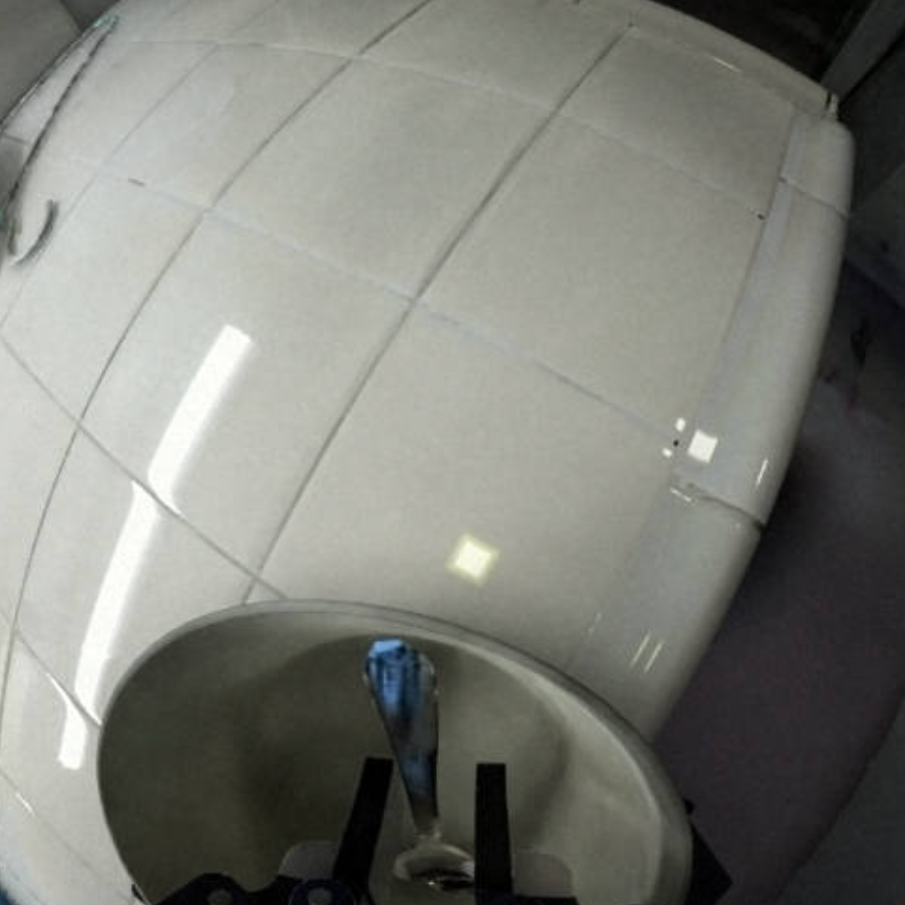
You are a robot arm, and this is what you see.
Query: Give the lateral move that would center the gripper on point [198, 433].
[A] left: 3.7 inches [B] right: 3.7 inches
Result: A
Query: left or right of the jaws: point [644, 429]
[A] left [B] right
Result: B
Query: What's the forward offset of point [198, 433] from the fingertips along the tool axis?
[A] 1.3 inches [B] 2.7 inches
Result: B
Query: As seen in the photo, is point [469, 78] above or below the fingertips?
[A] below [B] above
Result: B
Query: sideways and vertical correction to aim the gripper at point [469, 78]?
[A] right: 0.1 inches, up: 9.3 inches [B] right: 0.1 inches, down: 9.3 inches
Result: A
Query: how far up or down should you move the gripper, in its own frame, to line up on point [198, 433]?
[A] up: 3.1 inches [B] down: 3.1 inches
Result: A
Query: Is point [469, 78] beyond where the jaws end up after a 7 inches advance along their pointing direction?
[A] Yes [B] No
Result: B
